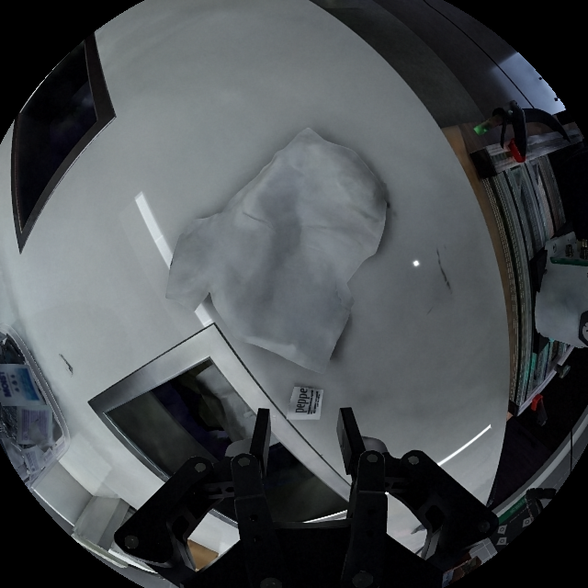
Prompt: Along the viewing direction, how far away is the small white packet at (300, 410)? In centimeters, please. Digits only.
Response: 14.1

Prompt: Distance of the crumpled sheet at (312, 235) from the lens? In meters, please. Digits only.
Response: 0.122

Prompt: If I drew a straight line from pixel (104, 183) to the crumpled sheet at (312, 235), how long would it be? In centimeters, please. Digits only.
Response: 15.6

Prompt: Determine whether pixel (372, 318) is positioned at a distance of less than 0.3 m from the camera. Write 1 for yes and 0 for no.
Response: 1

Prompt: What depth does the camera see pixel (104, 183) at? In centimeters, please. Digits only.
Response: 11.0

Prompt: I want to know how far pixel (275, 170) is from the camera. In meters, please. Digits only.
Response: 0.100

